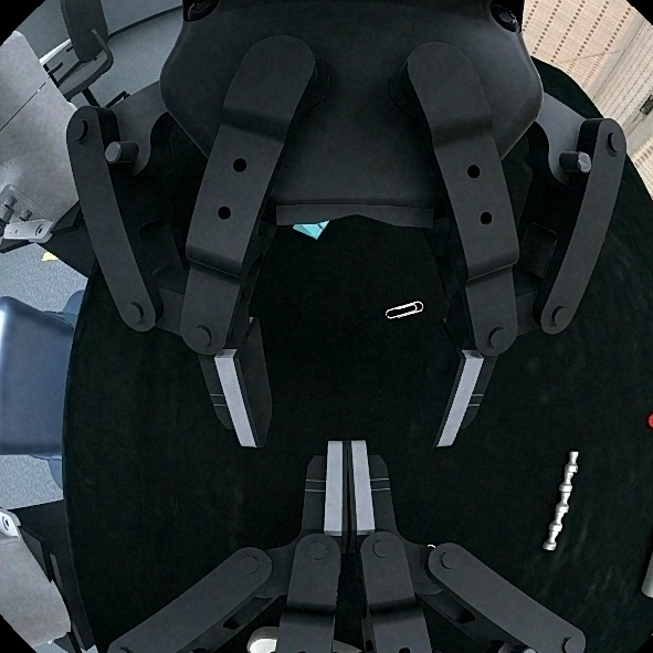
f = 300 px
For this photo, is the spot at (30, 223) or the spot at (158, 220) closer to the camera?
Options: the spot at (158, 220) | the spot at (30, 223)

the spot at (158, 220)

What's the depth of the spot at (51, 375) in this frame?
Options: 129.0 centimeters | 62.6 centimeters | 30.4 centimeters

30.4 centimeters

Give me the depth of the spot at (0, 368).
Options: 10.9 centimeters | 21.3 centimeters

21.3 centimeters

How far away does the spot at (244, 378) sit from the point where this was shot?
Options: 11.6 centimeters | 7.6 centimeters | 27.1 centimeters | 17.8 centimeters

7.6 centimeters

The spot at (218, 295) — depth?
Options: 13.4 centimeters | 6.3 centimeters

6.3 centimeters

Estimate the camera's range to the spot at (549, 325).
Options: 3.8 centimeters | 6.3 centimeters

6.3 centimeters

